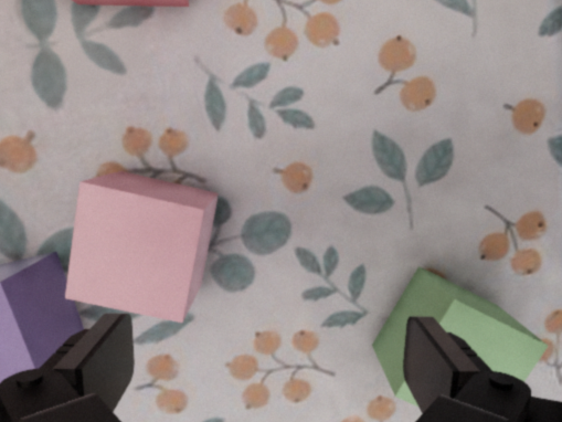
**Judging by the image, how wide do you think the pink cube near column 130, row 239 is, in cm? Use a full sentence.**
The pink cube near column 130, row 239 is roughly 8.2 centimetres across.

**Give me the depth of the pink cube near column 130, row 239. (in cm) Use a full sentence.**
Along the camera's viewing axis, the pink cube near column 130, row 239 is 25.9 centimetres out.

